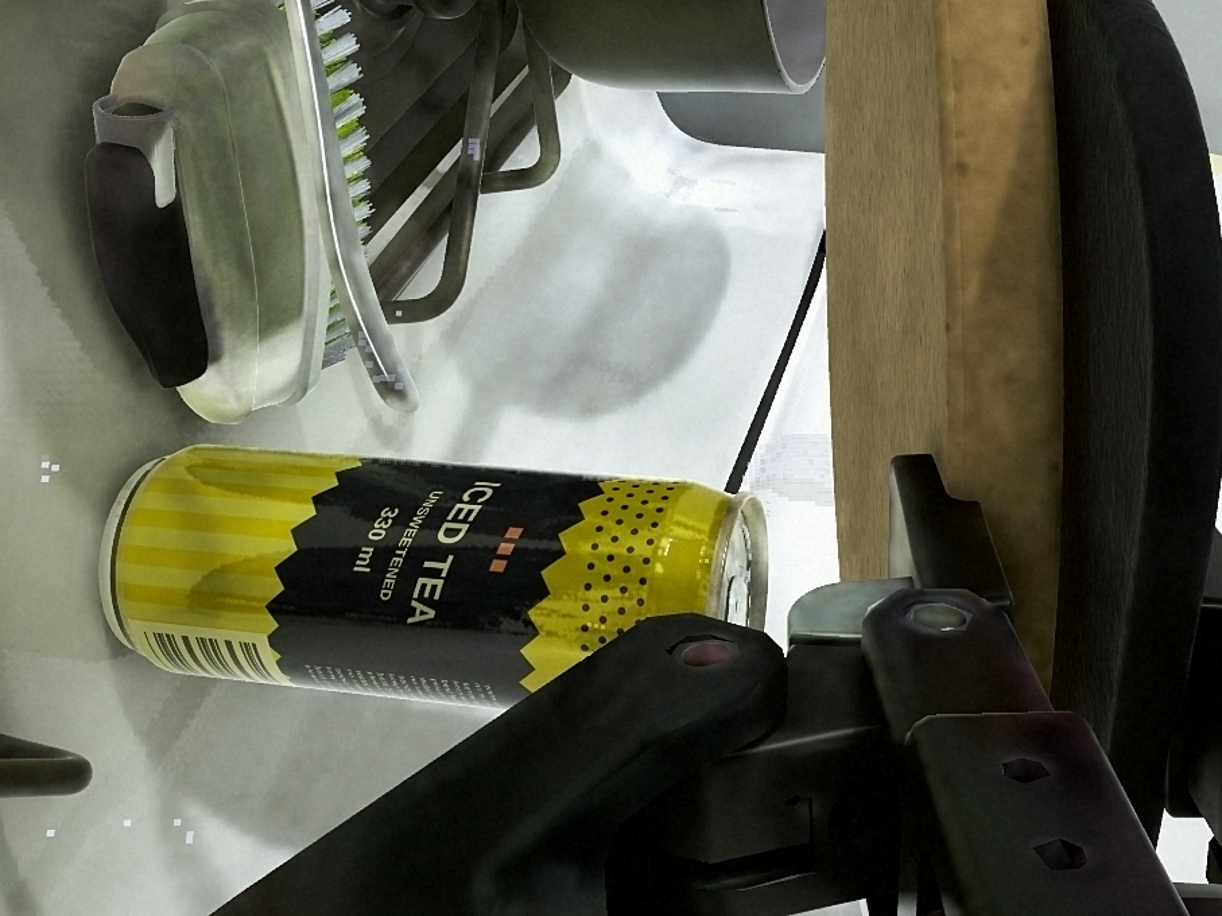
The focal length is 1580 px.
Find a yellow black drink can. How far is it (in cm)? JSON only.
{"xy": [198, 601], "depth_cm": 35.8}
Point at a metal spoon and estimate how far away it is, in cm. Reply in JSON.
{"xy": [357, 305], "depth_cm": 27.5}
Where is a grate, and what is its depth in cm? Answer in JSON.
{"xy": [416, 311], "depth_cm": 46.7}
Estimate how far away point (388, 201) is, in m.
0.52
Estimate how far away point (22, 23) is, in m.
0.33
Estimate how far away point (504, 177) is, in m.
0.55
